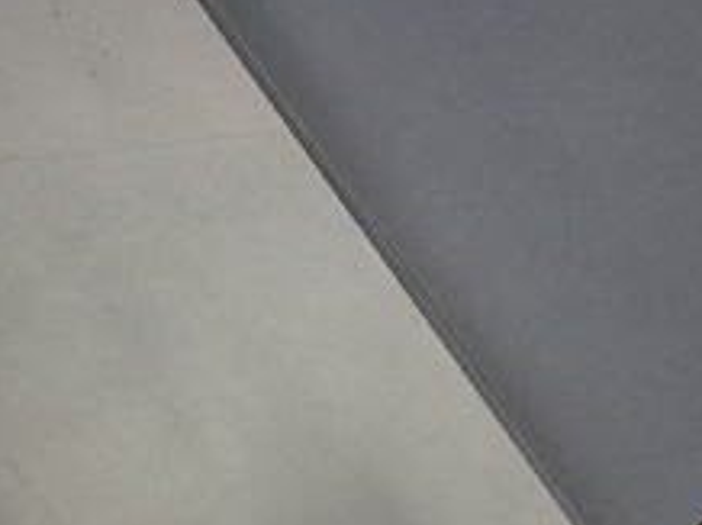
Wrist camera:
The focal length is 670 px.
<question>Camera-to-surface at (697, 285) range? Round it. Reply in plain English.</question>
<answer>From where the picture was taken, the surface at (697, 285) is about 0.42 meters away.</answer>
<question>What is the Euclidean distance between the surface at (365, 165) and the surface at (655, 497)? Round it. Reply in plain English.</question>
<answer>The distance of the surface at (365, 165) from the surface at (655, 497) is about 0.34 meters.</answer>
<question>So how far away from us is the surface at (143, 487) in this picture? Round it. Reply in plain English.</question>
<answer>Looking through the camera, the surface at (143, 487) is about 0.34 meters away.</answer>
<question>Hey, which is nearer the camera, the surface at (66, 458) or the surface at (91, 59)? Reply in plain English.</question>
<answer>Checking the surface at (66, 458) against the surface at (91, 59), the one with less depth is the surface at (66, 458).</answer>
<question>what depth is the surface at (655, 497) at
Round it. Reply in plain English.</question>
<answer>In this image, the depth of the surface at (655, 497) is roughly 0.47 meters.</answer>
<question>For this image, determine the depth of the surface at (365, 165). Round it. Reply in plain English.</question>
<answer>The surface at (365, 165) appears at a camera distance of 0.57 meters.</answer>
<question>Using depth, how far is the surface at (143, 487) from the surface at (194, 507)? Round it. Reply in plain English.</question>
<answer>The straight-line distance between the surface at (143, 487) and the surface at (194, 507) is 0.03 meters.</answer>
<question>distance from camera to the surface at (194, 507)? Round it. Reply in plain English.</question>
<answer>The distance from the camera to the surface at (194, 507) is 0.34 meters.</answer>
